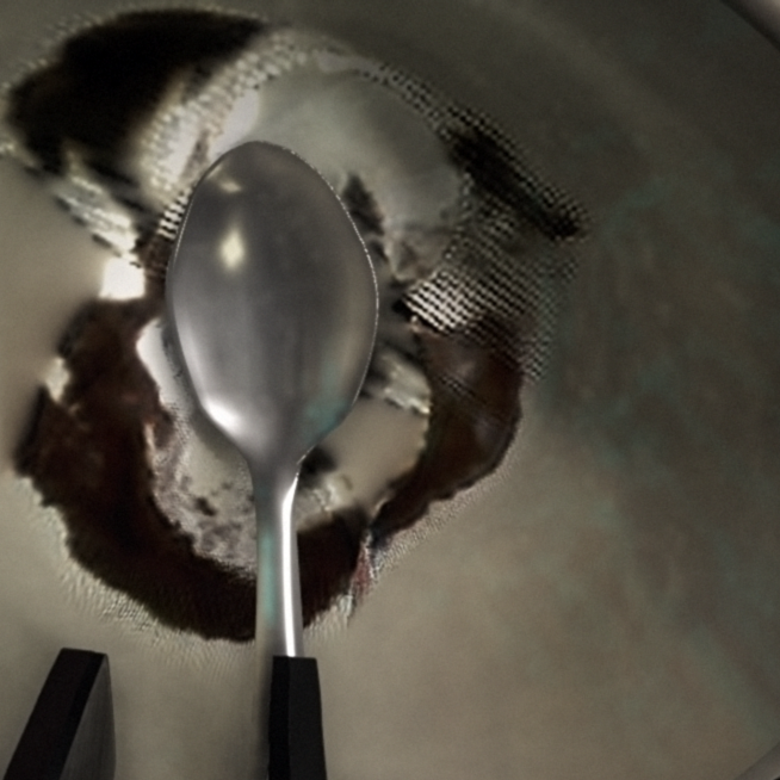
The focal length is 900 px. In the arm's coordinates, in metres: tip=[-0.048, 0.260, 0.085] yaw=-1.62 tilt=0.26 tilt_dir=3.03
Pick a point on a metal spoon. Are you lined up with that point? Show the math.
Metal spoon: at (302, 342)
Where the gripper would land: (217, 520)
Error right in the picture ≈ 0.016 m
Error up in the picture ≈ 0.040 m
Picture right, in the arm's axes = (cos(yaw), sin(yaw)) = (cos(-1.62), sin(-1.62)) = (-0.049, -0.999)
Picture up, in the arm's axes = (-sin(yaw), cos(yaw)) = (0.999, -0.049)
Move = error right × picture right + error up × picture up = 0.016 × (-0.049, -0.999) + 0.040 × (0.999, -0.049) = (0.039, -0.018) m
Target = tip + move = (-0.048, 0.260) + (0.039, -0.018) = (-0.009, 0.242) m
Length of the move = √(0.039² + (-0.018)²) = 0.043 m
Lined up (within 0.02 m)? 0.043 ≥ 0.02, so no
